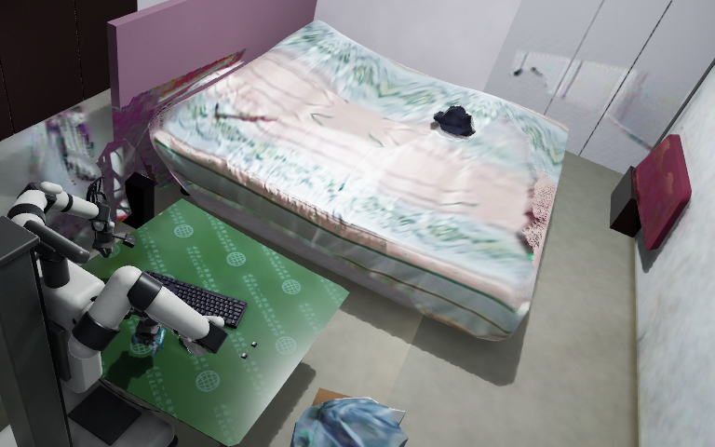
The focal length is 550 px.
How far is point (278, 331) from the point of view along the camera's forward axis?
213.2 cm

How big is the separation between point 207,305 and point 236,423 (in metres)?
0.49

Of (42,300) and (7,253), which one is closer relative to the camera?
(7,253)

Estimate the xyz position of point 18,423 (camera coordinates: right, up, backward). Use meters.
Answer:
(-0.948, -0.558, -1.529)

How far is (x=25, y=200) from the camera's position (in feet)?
4.84

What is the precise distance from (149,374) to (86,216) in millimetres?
577

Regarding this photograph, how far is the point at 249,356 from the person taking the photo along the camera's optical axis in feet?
6.62

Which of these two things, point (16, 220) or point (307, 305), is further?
point (307, 305)

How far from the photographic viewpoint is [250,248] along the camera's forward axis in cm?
243.1

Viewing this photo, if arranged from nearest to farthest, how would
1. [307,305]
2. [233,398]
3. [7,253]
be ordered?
[7,253], [233,398], [307,305]

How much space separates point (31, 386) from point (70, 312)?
0.793 ft

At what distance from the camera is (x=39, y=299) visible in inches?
51.10

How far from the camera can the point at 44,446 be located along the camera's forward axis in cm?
160.3

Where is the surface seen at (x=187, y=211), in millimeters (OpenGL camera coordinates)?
(-779, 53, -2508)

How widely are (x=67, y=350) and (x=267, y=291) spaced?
0.90 metres

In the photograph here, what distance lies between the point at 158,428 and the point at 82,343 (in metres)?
0.78

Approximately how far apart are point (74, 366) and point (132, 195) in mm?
1428

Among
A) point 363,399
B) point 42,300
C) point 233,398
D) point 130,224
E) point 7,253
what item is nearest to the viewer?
point 7,253

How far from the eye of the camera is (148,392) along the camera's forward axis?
182.1cm

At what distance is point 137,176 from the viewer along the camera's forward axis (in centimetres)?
278.9

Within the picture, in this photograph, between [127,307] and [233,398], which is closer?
[127,307]

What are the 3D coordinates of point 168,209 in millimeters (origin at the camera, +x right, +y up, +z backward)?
(-861, 61, -2487)

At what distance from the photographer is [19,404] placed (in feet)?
4.73
